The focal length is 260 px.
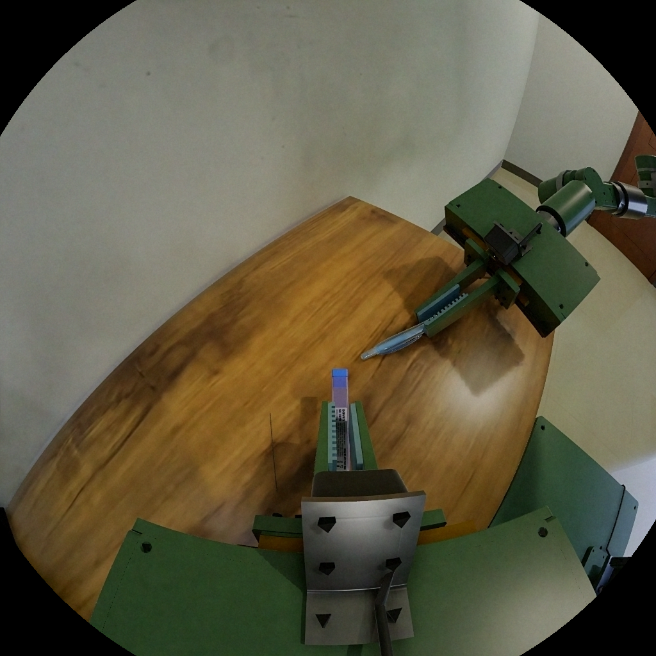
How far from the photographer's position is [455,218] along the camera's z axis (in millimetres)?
217

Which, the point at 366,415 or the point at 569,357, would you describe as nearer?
the point at 366,415

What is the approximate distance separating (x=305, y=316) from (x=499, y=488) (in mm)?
228

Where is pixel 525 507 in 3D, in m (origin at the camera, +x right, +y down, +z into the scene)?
(0.336, 0.306, 0.279)

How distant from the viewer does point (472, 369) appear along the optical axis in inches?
8.27

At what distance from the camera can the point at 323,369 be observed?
0.210 meters

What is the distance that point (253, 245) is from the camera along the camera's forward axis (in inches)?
11.30

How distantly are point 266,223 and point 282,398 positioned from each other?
0.653 ft

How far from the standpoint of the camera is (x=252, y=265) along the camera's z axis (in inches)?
10.93

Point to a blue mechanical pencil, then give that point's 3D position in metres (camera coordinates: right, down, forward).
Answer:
(398, 339), at (0.059, 0.010, 0.214)

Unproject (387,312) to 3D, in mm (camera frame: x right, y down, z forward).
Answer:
(56, -14, 243)

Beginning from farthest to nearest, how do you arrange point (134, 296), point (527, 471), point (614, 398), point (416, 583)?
point (614, 398) → point (527, 471) → point (134, 296) → point (416, 583)

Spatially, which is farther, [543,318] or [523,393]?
[523,393]

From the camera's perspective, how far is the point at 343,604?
0.041m

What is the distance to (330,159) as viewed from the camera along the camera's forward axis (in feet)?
0.960

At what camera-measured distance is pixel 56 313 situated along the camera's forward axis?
0.427 feet

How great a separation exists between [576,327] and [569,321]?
0.049 meters

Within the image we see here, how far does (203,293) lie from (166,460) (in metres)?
0.170
